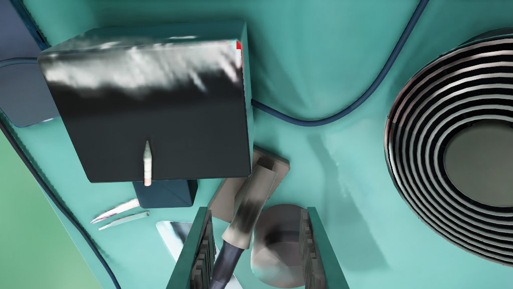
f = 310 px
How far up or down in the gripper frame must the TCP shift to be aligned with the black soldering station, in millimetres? up by 52 millimetres
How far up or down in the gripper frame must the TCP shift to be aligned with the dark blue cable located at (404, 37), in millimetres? up by 83 millimetres
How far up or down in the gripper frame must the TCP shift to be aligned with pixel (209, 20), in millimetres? up by 98 millimetres
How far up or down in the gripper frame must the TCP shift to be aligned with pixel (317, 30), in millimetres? up by 89 millimetres
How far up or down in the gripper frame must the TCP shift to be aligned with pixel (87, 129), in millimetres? up by 22 millimetres
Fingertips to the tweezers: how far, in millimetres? 309 millimetres
